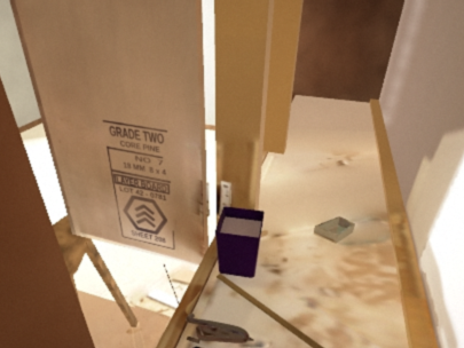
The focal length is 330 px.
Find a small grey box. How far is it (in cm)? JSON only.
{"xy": [346, 228], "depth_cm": 67.3}
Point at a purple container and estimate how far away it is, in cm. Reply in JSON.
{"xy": [240, 247], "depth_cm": 54.4}
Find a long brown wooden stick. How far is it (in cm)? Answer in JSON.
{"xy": [249, 297], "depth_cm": 54.7}
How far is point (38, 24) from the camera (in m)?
0.56
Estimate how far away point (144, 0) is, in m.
0.49
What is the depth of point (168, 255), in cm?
77.1
